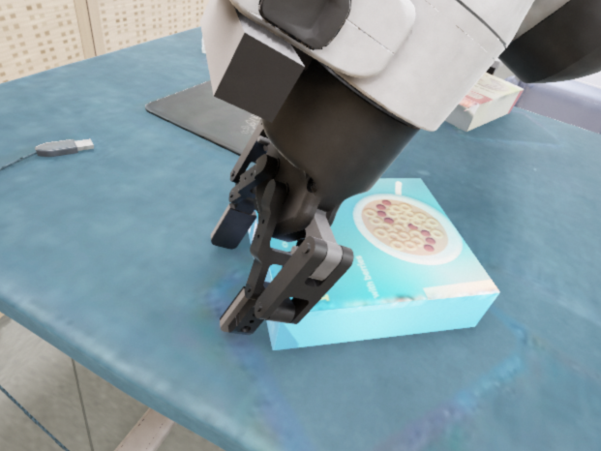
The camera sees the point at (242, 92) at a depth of 146 mm.
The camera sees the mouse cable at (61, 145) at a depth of 380 mm.
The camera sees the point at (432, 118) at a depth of 179 mm.
